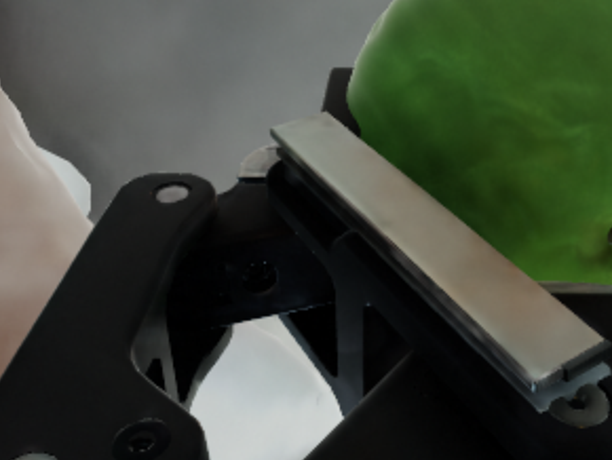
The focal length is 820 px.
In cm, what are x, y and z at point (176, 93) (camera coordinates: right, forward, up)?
(-3.4, 22.6, 3.7)

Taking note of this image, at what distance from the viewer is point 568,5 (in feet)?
0.383

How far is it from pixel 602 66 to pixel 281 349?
0.099m

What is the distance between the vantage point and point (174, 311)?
4.88 inches

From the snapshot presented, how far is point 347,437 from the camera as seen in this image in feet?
0.276

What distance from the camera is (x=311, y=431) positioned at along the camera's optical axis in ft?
0.614

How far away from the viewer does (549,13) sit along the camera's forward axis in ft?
0.383

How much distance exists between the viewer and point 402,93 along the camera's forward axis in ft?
0.417

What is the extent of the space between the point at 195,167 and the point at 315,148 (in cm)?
13.2

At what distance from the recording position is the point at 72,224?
193 millimetres

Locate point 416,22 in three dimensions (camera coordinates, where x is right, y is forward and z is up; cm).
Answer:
(1.8, 13.0, 3.4)

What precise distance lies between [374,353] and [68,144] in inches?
5.85

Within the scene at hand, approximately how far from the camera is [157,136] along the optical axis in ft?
0.762

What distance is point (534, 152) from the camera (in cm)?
11.5

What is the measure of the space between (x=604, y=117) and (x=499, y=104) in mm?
15

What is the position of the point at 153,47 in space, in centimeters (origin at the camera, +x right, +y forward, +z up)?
(-3.9, 21.8, 4.8)
